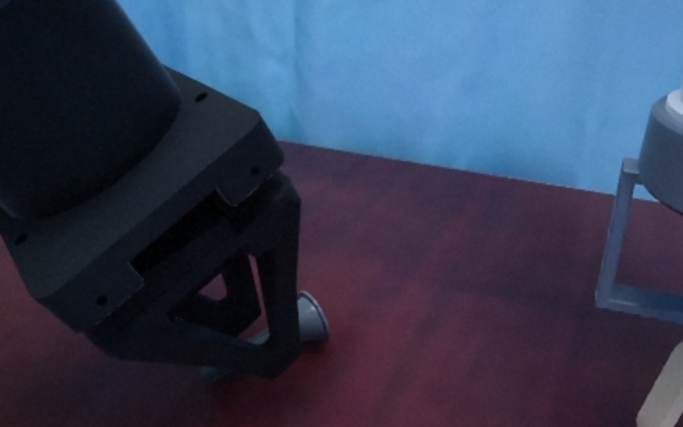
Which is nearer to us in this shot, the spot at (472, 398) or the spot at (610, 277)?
Of the spot at (472, 398) and the spot at (610, 277), the one in front from the camera's view is the spot at (610, 277).
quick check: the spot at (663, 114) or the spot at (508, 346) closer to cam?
Of the spot at (663, 114) and the spot at (508, 346), nearest the camera position is the spot at (663, 114).
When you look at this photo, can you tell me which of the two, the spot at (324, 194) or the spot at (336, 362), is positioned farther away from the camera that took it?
Out of the spot at (324, 194) and the spot at (336, 362), the one further from the camera is the spot at (324, 194).
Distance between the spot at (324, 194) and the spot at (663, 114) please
distance from the spot at (324, 194) to the spot at (663, 114) is roughly 309 millimetres
